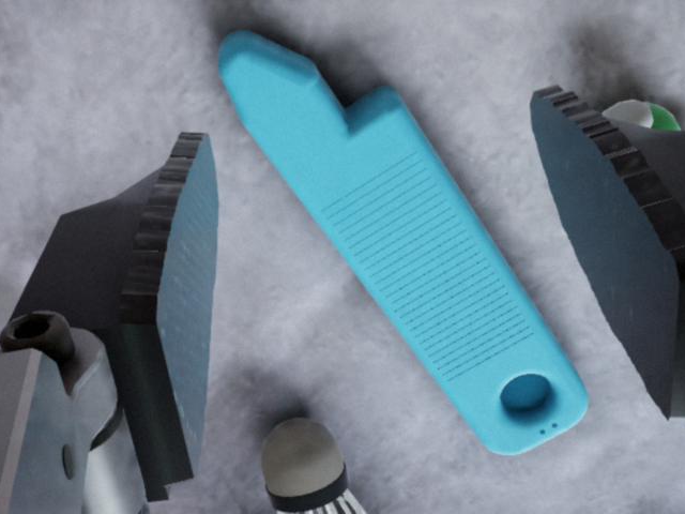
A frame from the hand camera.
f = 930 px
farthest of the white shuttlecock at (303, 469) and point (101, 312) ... The white shuttlecock at (303, 469)
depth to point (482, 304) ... 25.2 centimeters
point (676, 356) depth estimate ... 8.4 centimeters
